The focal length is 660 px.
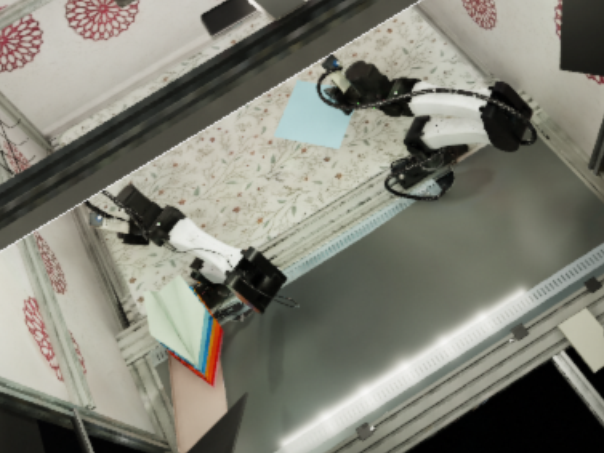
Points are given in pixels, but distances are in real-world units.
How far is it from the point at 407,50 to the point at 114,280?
104.1cm

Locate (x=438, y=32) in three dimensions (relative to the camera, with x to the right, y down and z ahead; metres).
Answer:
(0.396, -0.565, 1.914)

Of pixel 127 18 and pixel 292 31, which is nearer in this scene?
pixel 292 31

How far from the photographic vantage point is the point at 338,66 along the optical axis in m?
1.56

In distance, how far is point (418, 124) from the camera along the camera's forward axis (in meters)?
1.59

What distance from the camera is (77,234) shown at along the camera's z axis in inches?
75.03

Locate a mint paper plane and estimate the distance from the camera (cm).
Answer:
(162, 308), 152.3 cm

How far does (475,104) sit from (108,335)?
3.386 feet

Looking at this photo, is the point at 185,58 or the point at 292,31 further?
the point at 185,58

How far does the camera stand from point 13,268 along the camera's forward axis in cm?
133.1

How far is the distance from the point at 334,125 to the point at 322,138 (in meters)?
0.05

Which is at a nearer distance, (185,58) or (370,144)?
(370,144)

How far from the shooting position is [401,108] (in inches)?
58.16

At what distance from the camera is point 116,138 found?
710 millimetres

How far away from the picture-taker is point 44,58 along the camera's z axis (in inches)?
73.40

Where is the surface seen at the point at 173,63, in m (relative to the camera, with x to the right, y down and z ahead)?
(-0.402, -0.514, 2.076)

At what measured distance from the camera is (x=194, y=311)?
5.010ft

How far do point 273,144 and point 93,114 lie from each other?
0.60 m
